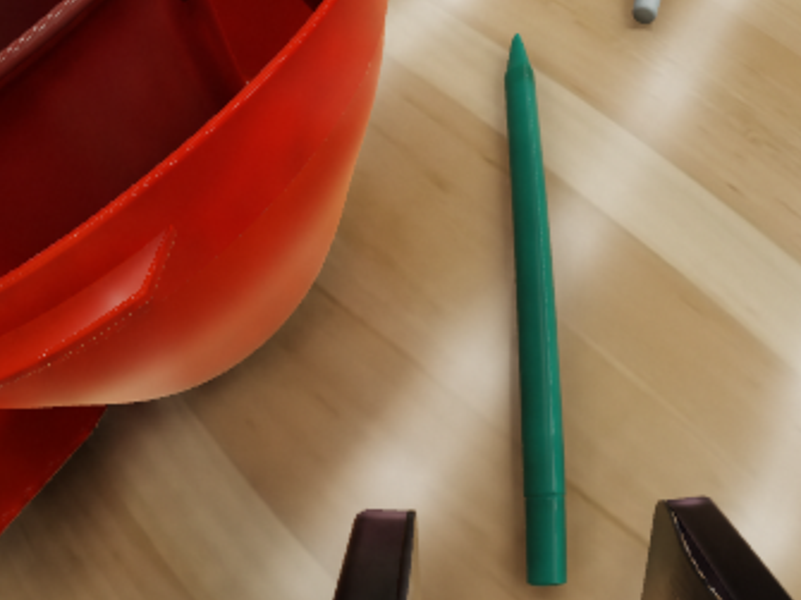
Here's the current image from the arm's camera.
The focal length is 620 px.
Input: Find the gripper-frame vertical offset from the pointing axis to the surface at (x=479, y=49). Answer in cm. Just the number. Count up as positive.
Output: 9
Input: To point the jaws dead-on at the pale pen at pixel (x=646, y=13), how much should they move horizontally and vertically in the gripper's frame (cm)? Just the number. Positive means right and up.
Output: [5, 11]
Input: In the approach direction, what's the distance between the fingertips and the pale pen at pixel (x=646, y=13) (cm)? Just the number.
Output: 12
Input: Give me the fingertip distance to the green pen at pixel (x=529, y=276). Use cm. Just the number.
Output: 7
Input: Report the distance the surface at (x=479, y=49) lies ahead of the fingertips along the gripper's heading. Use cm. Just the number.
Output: 12
